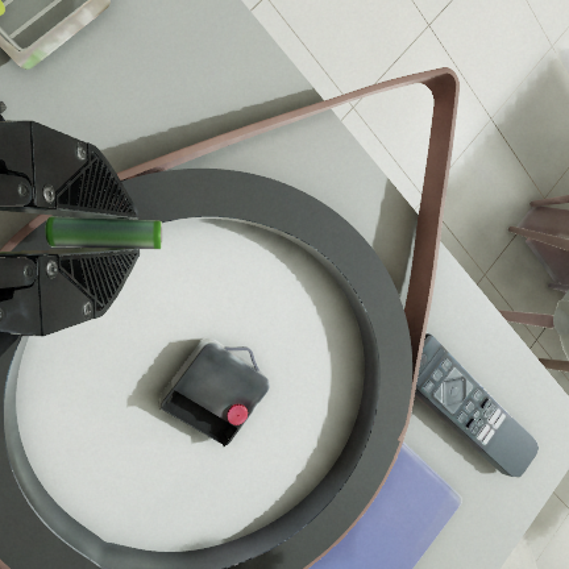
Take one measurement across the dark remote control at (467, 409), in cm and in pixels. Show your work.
Actual span ~ 4.7 cm
Edge pixels: (450, 427), (486, 391)
Span in pixels = sqrt((486 - 450)**2 + (427 - 391)**2) = 51 px
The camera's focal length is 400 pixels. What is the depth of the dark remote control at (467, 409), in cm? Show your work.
Distance = focal length * actual span / span in pixels = 400 * 4.7 / 51 = 36.9 cm
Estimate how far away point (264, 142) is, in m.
0.29
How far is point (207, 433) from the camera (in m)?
0.28
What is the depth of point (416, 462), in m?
0.35
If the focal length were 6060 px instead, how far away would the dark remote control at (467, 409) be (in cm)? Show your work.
Distance = focal length * actual span / span in pixels = 6060 * 4.7 / 51 = 558.5 cm
